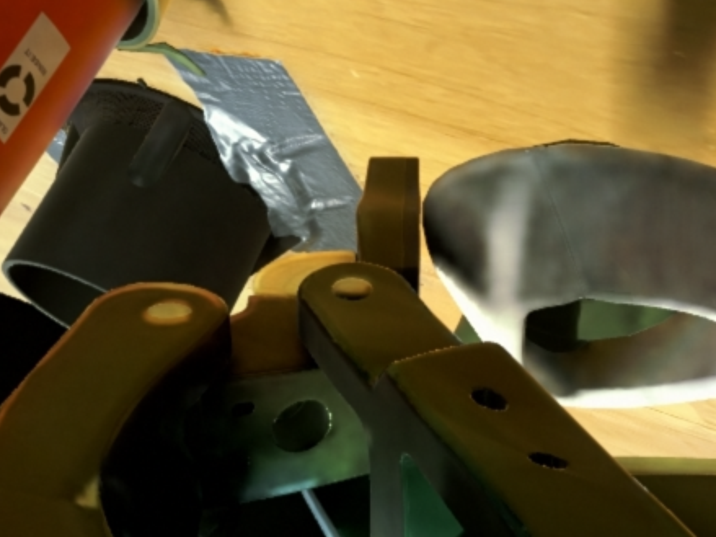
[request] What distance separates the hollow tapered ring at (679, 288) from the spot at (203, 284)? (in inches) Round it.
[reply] 11 inches
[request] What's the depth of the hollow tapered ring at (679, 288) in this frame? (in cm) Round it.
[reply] 13 centimetres
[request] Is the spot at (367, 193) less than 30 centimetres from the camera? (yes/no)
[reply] yes
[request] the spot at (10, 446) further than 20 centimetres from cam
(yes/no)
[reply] no
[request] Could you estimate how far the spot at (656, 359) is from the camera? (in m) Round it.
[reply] 0.20 metres
